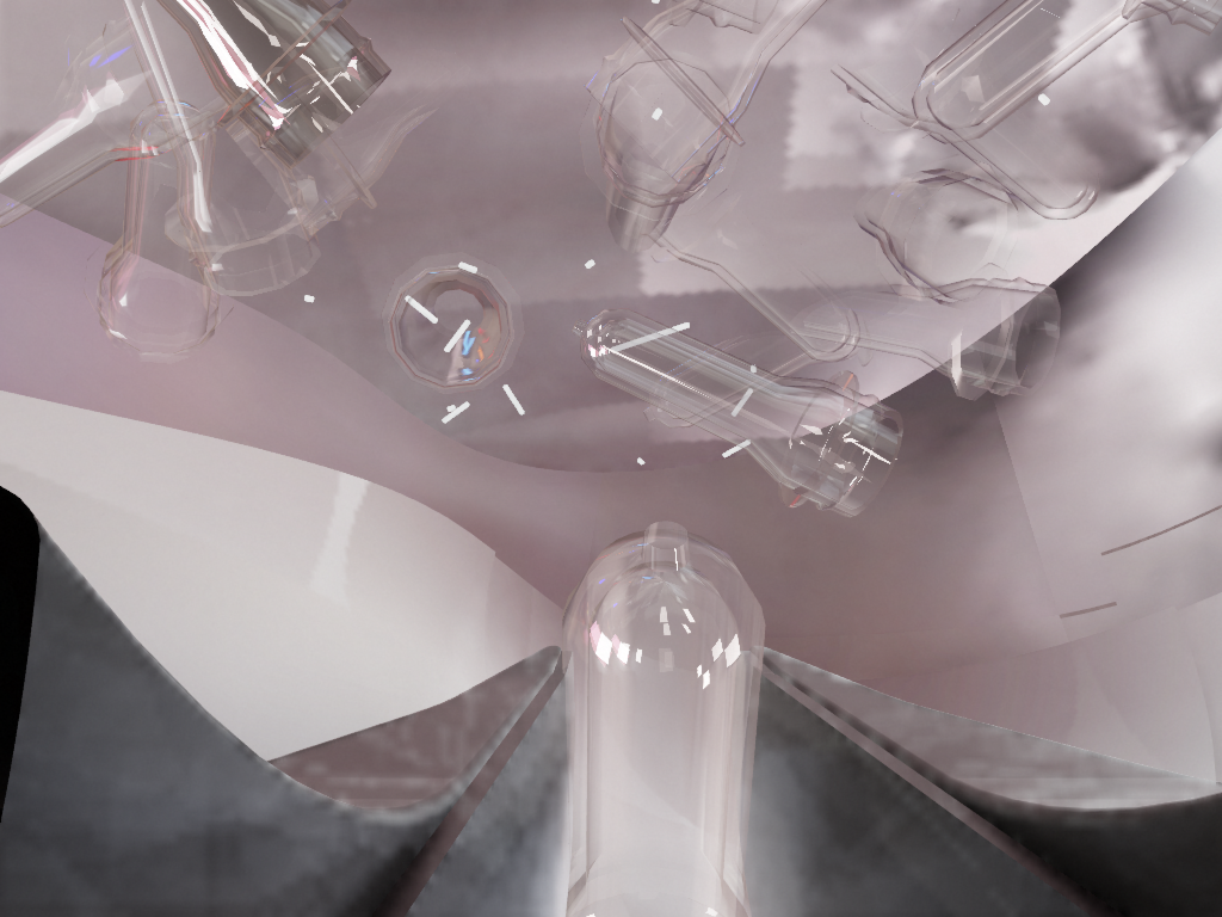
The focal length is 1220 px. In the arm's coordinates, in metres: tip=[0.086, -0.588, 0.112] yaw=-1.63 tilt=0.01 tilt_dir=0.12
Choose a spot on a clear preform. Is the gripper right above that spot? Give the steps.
Clear preform: pixel (271, 78)
Spot straight below the gripper: (629, 95)
Offset right in the picture ≈ -0.057 m
Offset up in the picture ≈ 0.016 m
Picture right, in the arm's axes = (cos(yaw), sin(yaw)) = (cos(-1.63), sin(-1.63)) = (-0.059, -0.998)
Picture up, in the arm's axes = (-sin(yaw), cos(yaw)) = (0.998, -0.059)
Move = offset right * picture right + offset up * picture up = -0.057 * (-0.059, -0.998) + 0.016 * (0.998, -0.059) = (0.019, 0.056) m
Target = tip + move = (0.086, -0.588) + (0.019, 0.056) = (0.105, -0.532) m
Length of the move = sqrt(0.019^2 + 0.056^2) = 0.059 m
Lined up (within 0.02 m)? 0.059 >= 0.02, so no
